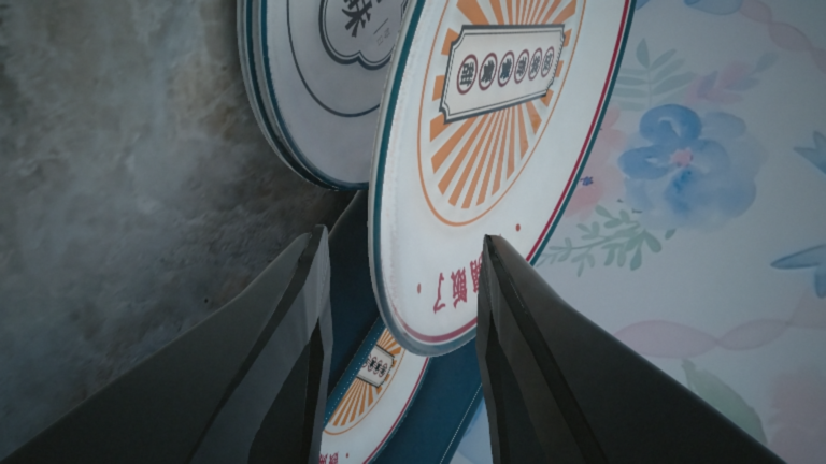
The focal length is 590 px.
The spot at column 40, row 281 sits 0.160 m from the gripper's fingertips.
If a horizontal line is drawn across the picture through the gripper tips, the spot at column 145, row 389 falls below it.
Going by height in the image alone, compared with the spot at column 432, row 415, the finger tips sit higher.
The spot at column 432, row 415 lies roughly 0.398 m from the fingertips.
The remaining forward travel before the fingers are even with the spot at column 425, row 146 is 0.055 m.
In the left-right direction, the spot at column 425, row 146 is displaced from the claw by 0.004 m to the right.
